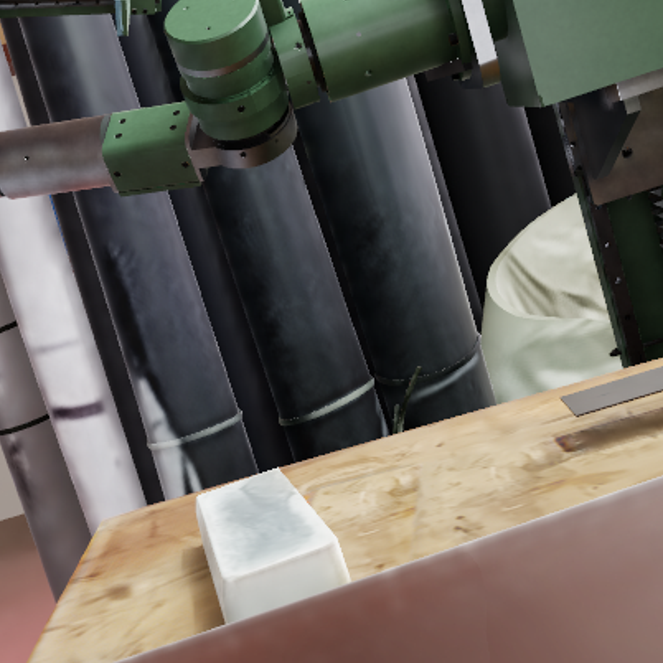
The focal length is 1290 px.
Of the two, the long flat grey strip at (x=655, y=376) and point (x=362, y=378), the farther is point (x=362, y=378).
The estimated distance from point (x=362, y=378) to the long flat grey strip at (x=655, y=376) is 1.13 metres.
Relative to the camera, point (x=380, y=215) sits at a depth of 1.85 metres.
